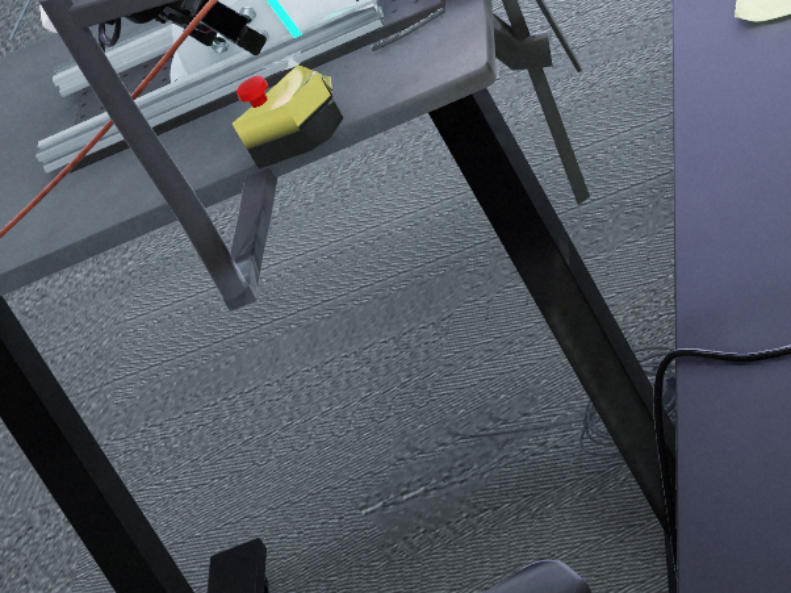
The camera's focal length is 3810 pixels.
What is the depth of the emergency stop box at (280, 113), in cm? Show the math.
True span ~ 10.5 cm
Edges: (235, 129), (332, 97)
Apparent span = sqrt((332 - 235)**2 + (129 - 97)**2) = 102 px
Distance = focal length * true span / apparent span = 3810 * 10.5 / 102 = 392.2 cm
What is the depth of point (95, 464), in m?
4.436
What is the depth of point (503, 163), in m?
4.172
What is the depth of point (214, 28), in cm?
375.8
